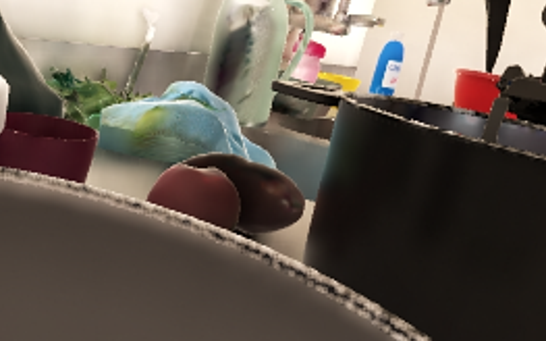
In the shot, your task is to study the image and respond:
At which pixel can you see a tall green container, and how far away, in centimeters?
[260, 21], 91.9 centimeters

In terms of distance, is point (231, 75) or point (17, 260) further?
point (231, 75)

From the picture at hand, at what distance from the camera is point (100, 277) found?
15.7cm

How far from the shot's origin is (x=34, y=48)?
596 millimetres

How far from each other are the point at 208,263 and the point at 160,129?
1.536 feet

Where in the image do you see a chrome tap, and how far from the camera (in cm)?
(320, 5), 133.3 cm

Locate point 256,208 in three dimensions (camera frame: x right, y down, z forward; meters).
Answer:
(-0.014, 0.027, 0.430)

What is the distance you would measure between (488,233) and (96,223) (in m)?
0.182

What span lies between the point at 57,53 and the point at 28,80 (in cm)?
22.1

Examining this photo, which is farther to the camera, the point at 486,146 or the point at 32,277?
the point at 486,146

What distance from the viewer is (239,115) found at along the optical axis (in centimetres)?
95.1

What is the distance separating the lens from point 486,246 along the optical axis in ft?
0.914

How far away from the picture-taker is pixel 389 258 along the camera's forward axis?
0.306m

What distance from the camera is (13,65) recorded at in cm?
41.5

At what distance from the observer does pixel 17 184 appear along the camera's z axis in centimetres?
15.2

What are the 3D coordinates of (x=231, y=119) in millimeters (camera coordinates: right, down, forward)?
(-55, -62, 757)

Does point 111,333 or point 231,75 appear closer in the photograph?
point 111,333

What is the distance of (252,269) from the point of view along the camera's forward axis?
143mm

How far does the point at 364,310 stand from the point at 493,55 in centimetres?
36.0
